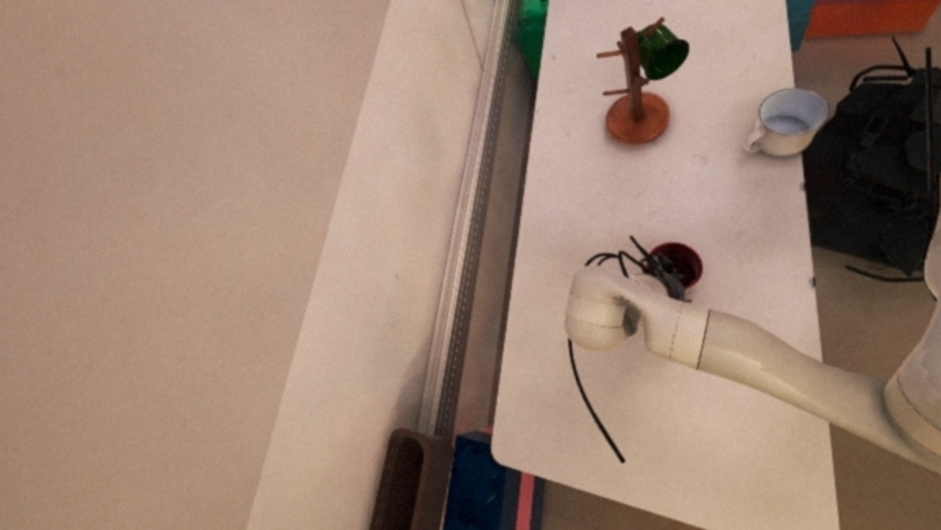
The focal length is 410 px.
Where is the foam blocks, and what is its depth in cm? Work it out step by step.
Pixel: (492, 515)
Endpoints: (445, 506), (517, 517)
Apparent size = sqrt((517 - 445)^2 + (517 - 506)^2) = 73 px
Actual size: about 19.3 cm
Distance = focal length * actual size / apparent size = 410 * 19.3 / 73 = 108.4 cm
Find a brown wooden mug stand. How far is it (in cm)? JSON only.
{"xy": [627, 119], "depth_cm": 103.8}
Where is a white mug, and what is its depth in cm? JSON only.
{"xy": [785, 135], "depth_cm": 81.0}
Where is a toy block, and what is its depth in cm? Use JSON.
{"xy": [876, 14], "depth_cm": 127.7}
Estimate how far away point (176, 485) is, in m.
0.543
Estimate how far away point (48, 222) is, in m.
0.428
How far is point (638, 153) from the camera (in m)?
1.020
